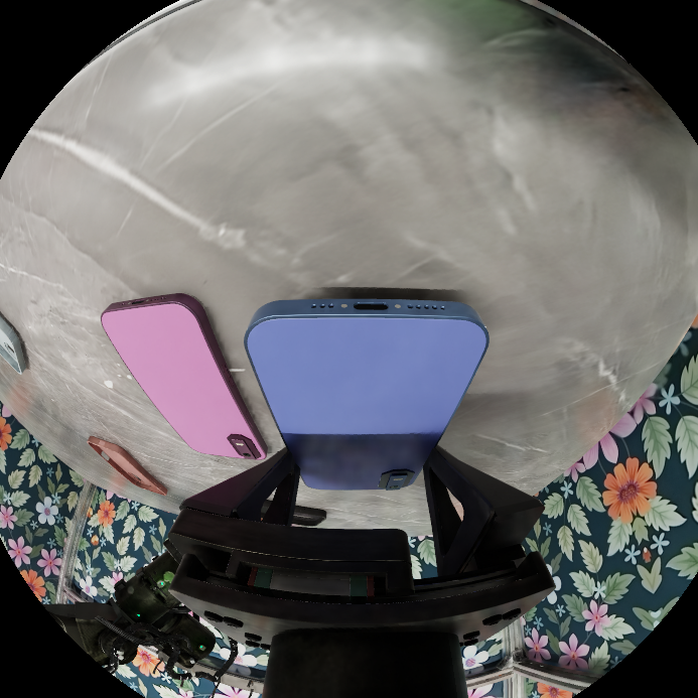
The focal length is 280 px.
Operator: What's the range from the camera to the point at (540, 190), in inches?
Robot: The distance between the lens and the point at (540, 190) is 2.9 inches.
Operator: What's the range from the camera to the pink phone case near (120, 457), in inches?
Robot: The distance between the lens and the pink phone case near (120, 457) is 10.5 inches.
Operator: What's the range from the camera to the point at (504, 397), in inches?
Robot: The distance between the lens and the point at (504, 397) is 6.1 inches.
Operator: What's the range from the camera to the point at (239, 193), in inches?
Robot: The distance between the lens and the point at (239, 193) is 3.2 inches.
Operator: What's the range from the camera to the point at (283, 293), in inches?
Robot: The distance between the lens and the point at (283, 293) is 4.4 inches.
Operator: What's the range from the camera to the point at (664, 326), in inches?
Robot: The distance between the lens and the point at (664, 326) is 4.1 inches.
